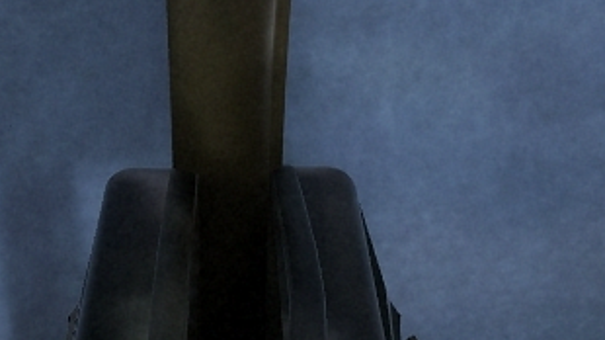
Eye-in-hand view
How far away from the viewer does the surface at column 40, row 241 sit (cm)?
15.9 centimetres

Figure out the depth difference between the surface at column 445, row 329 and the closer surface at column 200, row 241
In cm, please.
6.3 centimetres

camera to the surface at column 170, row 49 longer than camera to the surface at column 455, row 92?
no

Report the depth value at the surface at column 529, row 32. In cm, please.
15.0 centimetres

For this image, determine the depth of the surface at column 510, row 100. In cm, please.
15.5 centimetres

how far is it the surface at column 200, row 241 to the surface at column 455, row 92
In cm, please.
5.7 centimetres

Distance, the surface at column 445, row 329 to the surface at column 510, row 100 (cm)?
3.0 centimetres

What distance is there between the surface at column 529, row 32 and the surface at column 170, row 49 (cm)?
6.0 centimetres

